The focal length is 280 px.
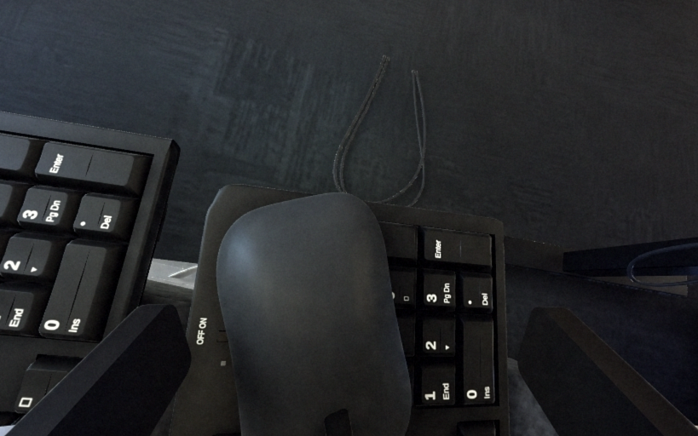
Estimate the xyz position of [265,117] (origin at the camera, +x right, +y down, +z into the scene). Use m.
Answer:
(-0.214, -0.259, 0.747)

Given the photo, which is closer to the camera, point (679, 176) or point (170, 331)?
point (170, 331)

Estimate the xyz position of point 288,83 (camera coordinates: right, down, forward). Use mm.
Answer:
(-158, -357, 773)

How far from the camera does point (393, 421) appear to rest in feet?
0.28

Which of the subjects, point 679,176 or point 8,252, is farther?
point 679,176

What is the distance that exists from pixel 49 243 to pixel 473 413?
0.18 metres

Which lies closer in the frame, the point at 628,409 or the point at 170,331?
the point at 628,409

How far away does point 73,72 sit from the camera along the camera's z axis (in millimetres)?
733

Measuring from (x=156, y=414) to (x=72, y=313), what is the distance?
0.07m

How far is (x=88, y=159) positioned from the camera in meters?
0.12

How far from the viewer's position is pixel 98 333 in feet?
0.34

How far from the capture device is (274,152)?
72.7 cm

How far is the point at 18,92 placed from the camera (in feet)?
2.33

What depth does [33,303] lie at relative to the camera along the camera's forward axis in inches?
3.99

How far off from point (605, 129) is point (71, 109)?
57.09 inches

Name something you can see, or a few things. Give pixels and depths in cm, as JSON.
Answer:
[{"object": "mouse", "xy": [322, 375], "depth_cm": 7.1}]

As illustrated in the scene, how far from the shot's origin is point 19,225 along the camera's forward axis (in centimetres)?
11.0

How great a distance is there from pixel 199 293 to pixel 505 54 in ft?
3.47
